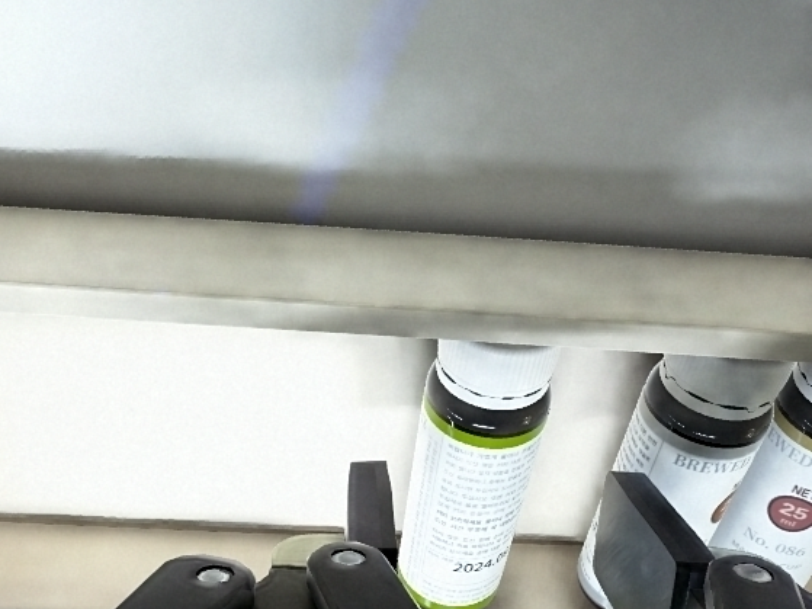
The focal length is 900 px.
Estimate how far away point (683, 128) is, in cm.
14.9
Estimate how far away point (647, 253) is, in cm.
16.1
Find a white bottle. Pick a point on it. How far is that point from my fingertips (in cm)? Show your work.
Where the fingertips would meet: at (489, 510), depth ≈ 17.4 cm
White bottle: at (487, 473), depth ≈ 16.8 cm
Forward = object depth - fingertip depth = 16.8 - 17.4 = -0.6 cm
Right of the fingertips ≈ -0.1 cm
Down from the fingertips ≈ -0.7 cm
Distance = sqrt(forward^2 + right^2 + down^2) = sqrt((-0.6)^2 + (-0.1)^2 + (-0.7)^2) = 0.9 cm
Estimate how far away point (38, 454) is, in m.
0.201
